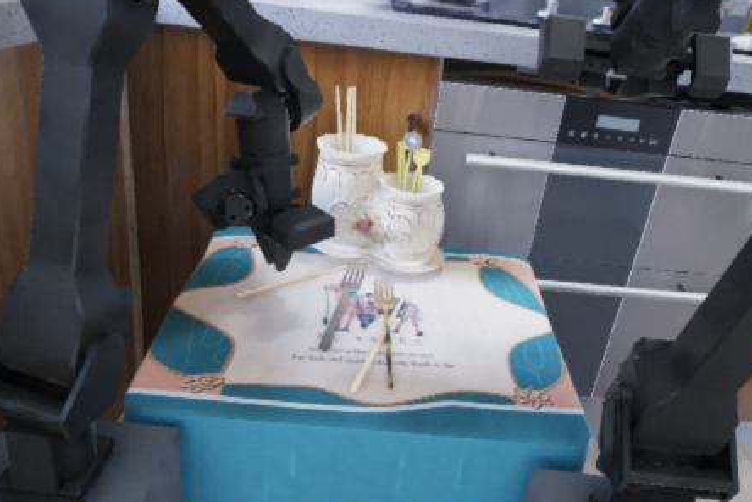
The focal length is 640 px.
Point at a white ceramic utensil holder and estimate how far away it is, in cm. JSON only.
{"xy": [359, 187], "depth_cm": 83.9}
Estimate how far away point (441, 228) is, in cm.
85.9
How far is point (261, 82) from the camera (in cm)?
65.2
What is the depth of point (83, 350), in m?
0.448
